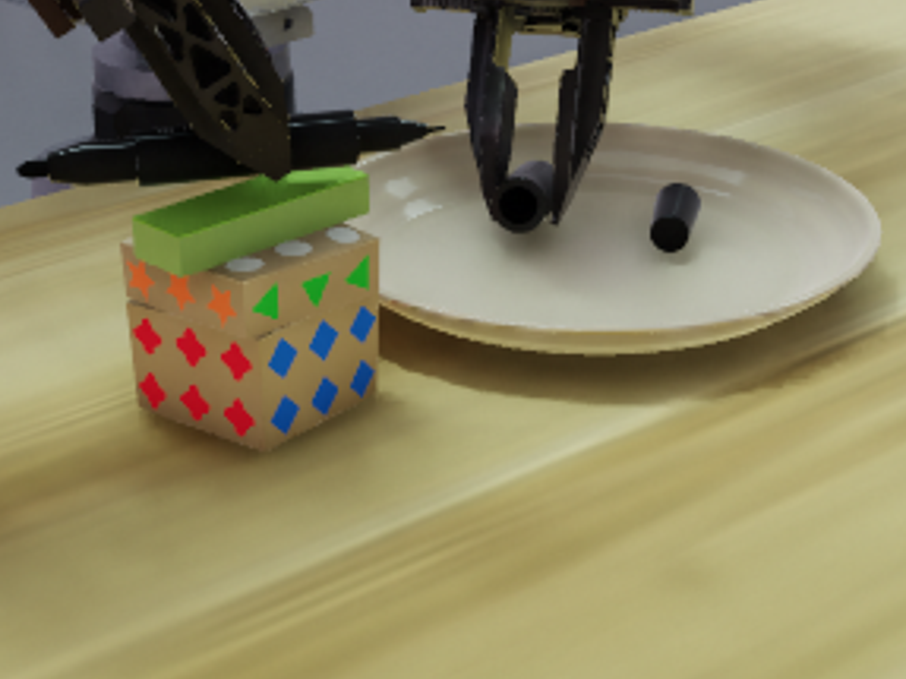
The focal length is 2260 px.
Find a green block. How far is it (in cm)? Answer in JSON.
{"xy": [329, 191], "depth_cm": 67.0}
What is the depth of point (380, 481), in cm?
64.8
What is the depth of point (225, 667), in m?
0.561
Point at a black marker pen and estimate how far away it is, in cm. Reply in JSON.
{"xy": [115, 159], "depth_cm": 64.9}
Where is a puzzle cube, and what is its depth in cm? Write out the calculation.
Position in the image: (317, 317)
Opposite edges: (133, 349), (378, 330)
Apparent size = sqrt((378 - 133)**2 + (349 - 330)**2) = 246 px
Actual size ~ 7.4 cm
Distance from the camera = focal length * actual size / apparent size = 2260 * 7.4 / 246 = 68.0 cm
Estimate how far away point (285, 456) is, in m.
0.663
